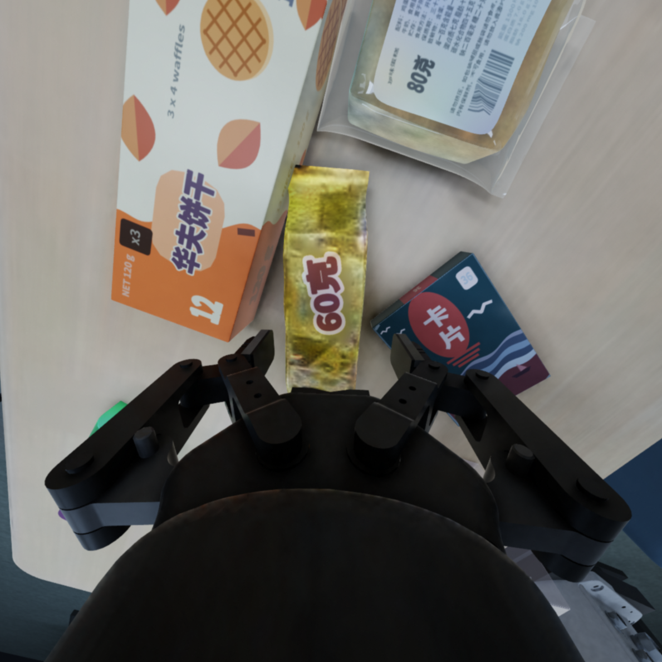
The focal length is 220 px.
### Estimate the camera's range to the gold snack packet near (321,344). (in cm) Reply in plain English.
The distance from the camera to the gold snack packet near (321,344) is 17.2 centimeters.

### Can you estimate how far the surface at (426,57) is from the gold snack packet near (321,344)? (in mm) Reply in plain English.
distance from the gold snack packet near (321,344) to the surface at (426,57) is roughly 168 millimeters

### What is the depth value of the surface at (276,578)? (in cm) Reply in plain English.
The estimated depth of the surface at (276,578) from the camera is 2.1 centimeters.

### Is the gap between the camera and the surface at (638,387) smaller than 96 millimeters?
nope

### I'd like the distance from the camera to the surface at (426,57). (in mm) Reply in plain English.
The distance between the lens and the surface at (426,57) is 103 millimeters.

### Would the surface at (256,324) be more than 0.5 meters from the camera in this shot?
nope

